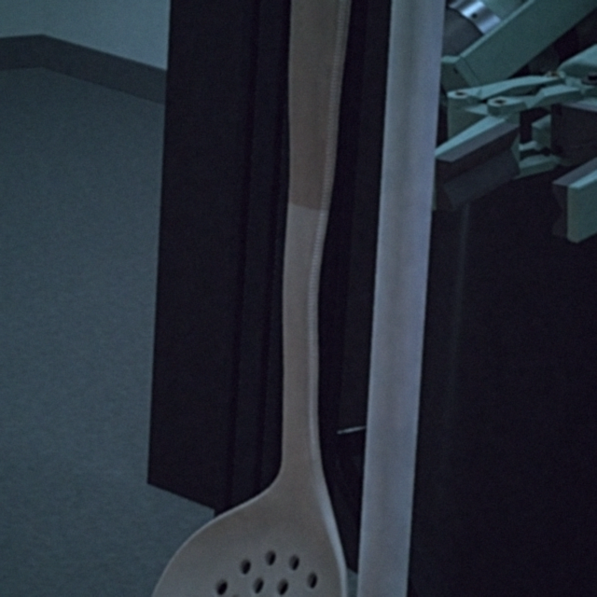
The z-distance from the camera to pixel x=579, y=56 is 1.035 metres.
In the depth comparison of pixel x=478, y=188 and pixel x=506, y=73, the closer one is pixel x=478, y=188.
From the viewpoint of this photo, the white utensil stand near x=412, y=215 is 0.879 metres away.
Judging by eye, the brown slotted skimmer spoon near x=288, y=524 is 0.899 metres from the camera.
